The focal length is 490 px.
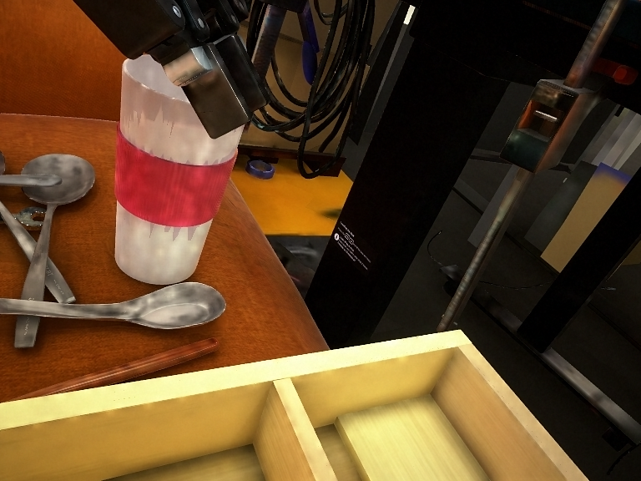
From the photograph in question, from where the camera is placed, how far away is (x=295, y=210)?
1517 mm

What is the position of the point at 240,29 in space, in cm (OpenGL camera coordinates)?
(-21.8, 57.7, -133.4)

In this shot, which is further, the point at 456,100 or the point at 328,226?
the point at 328,226

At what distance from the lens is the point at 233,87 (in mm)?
220

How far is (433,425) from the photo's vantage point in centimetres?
19.8

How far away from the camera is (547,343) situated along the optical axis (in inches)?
46.83

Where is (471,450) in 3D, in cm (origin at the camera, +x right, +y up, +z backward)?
(5.9, -8.2, -19.1)

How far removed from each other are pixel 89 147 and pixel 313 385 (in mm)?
469

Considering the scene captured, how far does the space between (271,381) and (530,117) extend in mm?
196

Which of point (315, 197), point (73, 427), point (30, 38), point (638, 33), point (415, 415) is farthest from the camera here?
point (315, 197)

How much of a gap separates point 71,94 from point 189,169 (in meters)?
0.38

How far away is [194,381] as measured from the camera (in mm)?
148

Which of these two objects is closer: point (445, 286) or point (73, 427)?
point (73, 427)

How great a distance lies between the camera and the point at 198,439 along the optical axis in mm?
159

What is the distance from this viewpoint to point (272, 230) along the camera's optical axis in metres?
1.38

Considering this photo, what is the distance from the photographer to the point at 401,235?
18.35 inches

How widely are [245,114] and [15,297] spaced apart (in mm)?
242
